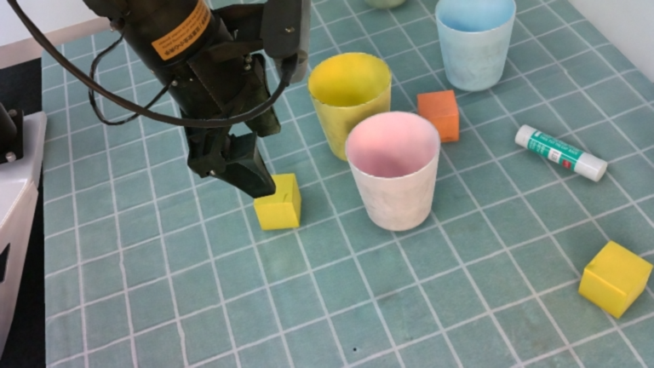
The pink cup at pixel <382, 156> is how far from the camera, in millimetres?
583 millimeters
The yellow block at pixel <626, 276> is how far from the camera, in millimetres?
474 millimeters
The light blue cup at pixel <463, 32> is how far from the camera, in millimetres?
609 millimeters
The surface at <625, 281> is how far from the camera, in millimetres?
472 millimeters
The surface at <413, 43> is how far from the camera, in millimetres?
743 millimeters
